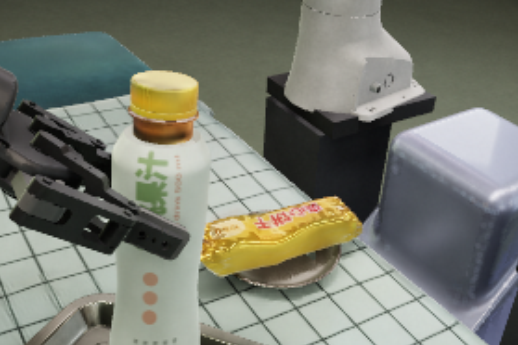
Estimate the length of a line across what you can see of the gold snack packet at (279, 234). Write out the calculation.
Physical size ~ 5.0 cm
Opposite edges: (274, 209), (285, 259)
Size in the image = sqrt((285 - 274)**2 + (259 - 209)**2) = 51 px
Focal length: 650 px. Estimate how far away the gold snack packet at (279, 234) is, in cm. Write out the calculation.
Distance = focal length * physical size / size in the image = 650 * 5.0 / 51 = 63.7 cm
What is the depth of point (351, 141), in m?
0.966
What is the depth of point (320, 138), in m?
0.919
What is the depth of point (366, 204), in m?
1.066
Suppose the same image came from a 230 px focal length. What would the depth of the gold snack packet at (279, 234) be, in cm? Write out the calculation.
Distance = focal length * physical size / size in the image = 230 * 5.0 / 51 = 22.5 cm
